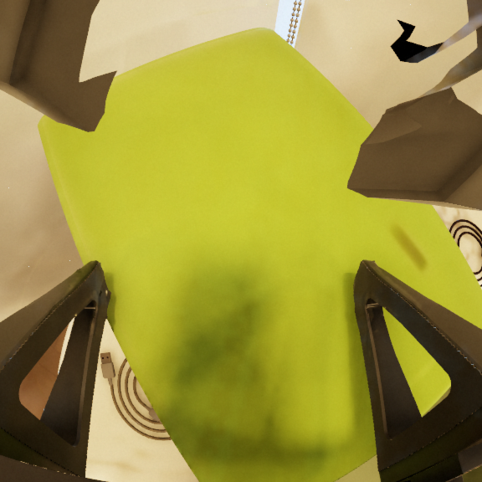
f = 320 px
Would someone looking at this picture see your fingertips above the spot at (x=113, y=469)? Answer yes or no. yes
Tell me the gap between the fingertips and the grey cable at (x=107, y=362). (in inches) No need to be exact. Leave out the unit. 12
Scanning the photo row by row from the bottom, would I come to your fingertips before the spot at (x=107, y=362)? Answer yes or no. no
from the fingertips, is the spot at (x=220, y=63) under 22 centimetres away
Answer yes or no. yes
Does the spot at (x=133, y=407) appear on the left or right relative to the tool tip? left
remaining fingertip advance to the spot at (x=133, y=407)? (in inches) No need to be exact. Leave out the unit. 2
